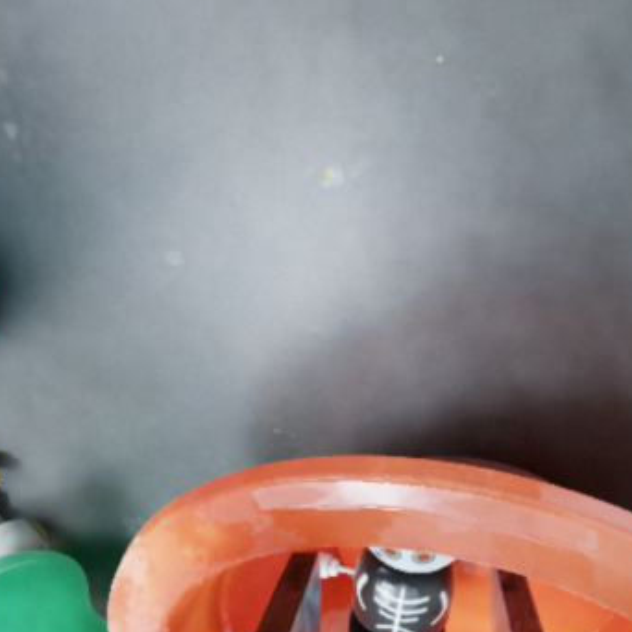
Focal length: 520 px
From the lens, the spot at (525, 150) is about 10.0 centimetres away.
The spot at (400, 499) lies at a distance from the spot at (89, 618) of about 19.4 centimetres.
From the spot at (65, 560) to the spot at (71, 575) it is 0.7 centimetres.
Checking the spot at (65, 560) against the spot at (156, 159), the one with less depth is the spot at (156, 159).
The estimated depth of the spot at (71, 575) from the camera is 22.7 centimetres.
The distance separating the spot at (525, 150) and the spot at (385, 370) is roughly 7.0 centimetres.
From the lens, the spot at (385, 370) is about 14.4 centimetres away.
